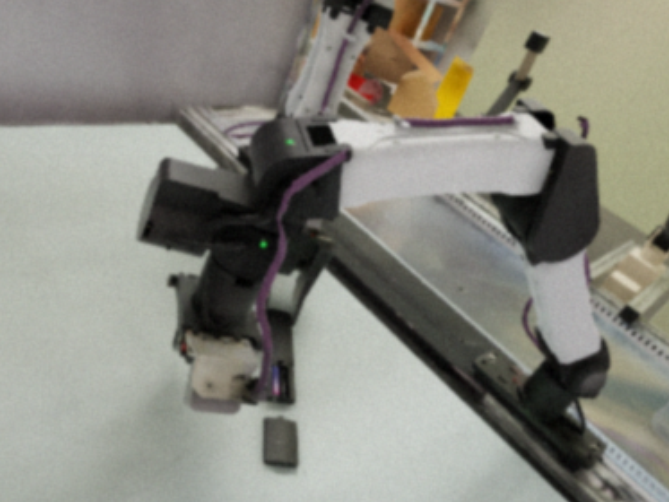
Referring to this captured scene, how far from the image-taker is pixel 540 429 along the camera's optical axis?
71.5 centimetres

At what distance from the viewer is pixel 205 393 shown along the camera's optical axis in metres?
0.41

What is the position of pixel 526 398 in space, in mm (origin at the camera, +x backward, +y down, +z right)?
(-730, 206, 266)

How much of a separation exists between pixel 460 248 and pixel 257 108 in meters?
0.61

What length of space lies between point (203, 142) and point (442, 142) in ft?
2.60

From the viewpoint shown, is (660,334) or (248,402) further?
(660,334)

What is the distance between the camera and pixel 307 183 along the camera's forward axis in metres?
0.39

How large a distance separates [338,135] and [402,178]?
0.06 meters

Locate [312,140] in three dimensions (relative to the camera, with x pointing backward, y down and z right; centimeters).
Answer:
(-41.0, -8.4, -1.7)

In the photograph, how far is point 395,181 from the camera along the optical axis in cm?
43.4

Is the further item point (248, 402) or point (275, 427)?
point (275, 427)

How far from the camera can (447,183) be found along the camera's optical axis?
0.45m

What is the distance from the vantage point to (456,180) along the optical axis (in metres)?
0.45

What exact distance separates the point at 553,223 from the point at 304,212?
0.736ft

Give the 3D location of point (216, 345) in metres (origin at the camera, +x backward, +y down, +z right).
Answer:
(-0.448, 0.081, -0.102)

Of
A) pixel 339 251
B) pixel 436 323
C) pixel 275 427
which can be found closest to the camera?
pixel 275 427

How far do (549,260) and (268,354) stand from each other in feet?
0.92

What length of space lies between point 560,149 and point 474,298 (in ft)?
1.84

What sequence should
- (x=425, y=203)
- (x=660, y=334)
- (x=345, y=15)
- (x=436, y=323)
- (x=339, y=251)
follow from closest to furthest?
(x=345, y=15) → (x=436, y=323) → (x=339, y=251) → (x=660, y=334) → (x=425, y=203)

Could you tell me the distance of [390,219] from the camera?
3.598ft

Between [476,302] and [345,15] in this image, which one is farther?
[476,302]

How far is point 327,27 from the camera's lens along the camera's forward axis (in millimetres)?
712

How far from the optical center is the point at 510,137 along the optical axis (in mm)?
439
